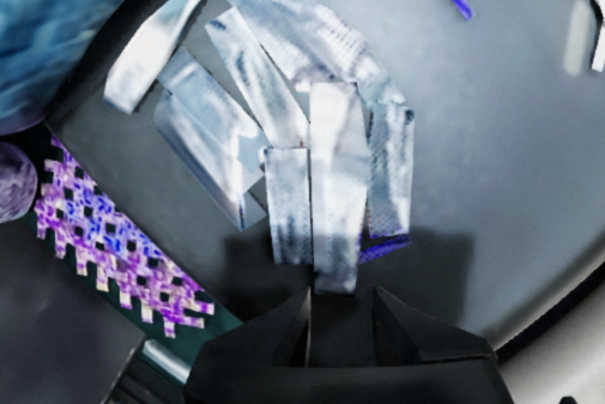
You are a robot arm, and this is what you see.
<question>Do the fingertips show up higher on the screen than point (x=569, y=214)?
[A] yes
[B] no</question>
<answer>B</answer>
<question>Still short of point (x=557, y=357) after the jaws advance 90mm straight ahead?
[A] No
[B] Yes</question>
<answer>A</answer>
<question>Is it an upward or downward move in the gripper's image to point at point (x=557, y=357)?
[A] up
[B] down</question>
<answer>B</answer>
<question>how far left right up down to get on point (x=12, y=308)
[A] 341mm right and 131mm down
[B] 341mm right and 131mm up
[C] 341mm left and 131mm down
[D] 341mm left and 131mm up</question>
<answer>C</answer>
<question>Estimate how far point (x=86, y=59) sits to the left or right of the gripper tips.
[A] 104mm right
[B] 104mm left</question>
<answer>B</answer>
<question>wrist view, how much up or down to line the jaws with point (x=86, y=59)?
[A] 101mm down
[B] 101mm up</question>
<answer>B</answer>
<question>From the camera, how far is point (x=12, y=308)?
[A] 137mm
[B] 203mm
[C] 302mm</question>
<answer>C</answer>
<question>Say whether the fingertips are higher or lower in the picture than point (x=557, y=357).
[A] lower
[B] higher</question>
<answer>B</answer>
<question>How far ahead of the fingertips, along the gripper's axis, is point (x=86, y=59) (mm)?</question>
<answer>6mm</answer>
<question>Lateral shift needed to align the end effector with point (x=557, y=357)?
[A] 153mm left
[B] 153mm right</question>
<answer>B</answer>
